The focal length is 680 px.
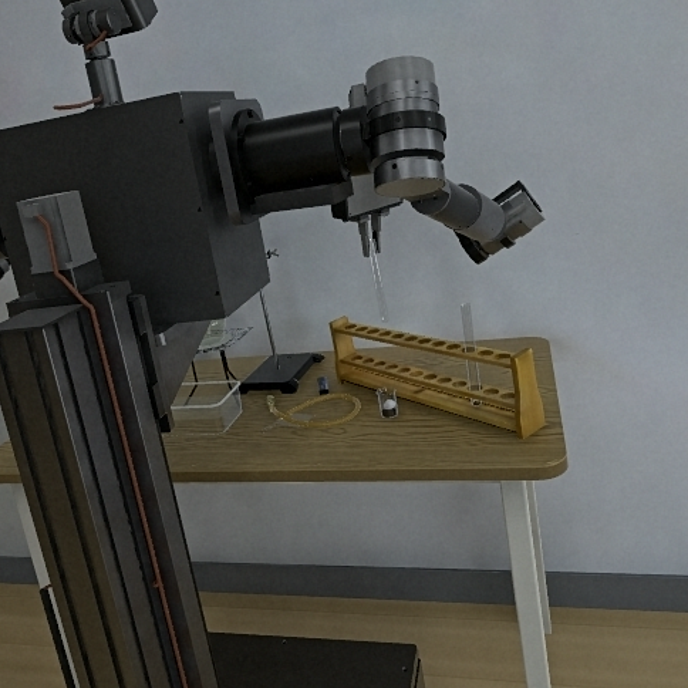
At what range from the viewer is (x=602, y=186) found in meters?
1.524

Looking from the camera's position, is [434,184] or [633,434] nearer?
[434,184]

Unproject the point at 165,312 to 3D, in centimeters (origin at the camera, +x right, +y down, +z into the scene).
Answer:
(-22.9, -4.2, 86.3)

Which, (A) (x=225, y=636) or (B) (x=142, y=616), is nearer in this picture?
(B) (x=142, y=616)

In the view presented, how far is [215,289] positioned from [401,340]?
0.599m

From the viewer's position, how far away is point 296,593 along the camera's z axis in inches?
82.00

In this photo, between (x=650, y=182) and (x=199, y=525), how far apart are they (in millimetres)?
1531

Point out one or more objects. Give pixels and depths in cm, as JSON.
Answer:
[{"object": "black lab stand", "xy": [272, 368], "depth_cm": 165.8}, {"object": "wooden test tube rack", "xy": [520, 414], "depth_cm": 118.2}]

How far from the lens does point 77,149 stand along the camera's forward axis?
0.812m

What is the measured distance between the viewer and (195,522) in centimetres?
209.4

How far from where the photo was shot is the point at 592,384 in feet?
5.533

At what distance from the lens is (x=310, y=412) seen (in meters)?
1.435

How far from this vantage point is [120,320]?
2.486 ft

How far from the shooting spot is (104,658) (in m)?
0.808

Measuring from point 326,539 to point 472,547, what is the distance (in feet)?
1.318

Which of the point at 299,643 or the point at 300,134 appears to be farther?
the point at 299,643

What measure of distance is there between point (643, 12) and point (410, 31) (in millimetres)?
478

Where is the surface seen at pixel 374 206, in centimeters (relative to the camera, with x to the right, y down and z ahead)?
(5.8, -26.7, 131.0)
